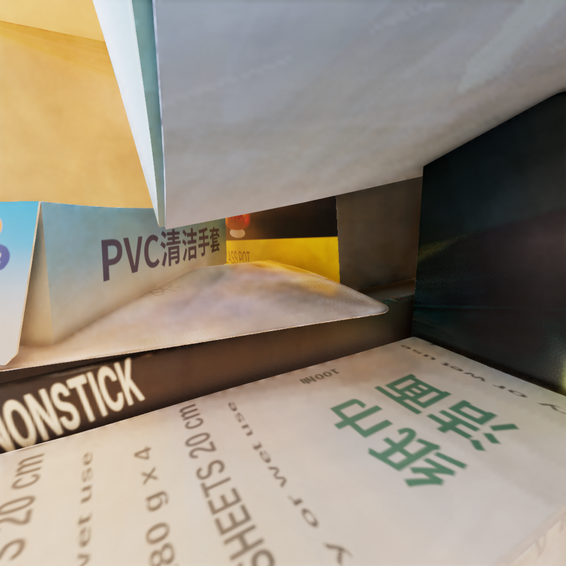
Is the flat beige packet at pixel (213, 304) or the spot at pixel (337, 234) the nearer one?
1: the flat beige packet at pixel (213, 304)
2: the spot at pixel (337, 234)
1
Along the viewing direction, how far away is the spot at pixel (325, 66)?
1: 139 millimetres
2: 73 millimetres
2
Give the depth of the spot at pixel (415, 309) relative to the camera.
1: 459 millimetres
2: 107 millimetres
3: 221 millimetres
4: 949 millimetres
3
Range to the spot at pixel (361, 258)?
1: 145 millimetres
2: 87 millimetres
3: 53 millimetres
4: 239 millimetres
4
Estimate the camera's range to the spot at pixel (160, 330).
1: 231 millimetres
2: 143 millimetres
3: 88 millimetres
2
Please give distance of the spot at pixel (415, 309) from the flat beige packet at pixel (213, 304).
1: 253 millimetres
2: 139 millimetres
2
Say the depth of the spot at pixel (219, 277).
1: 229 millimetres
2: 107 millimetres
1
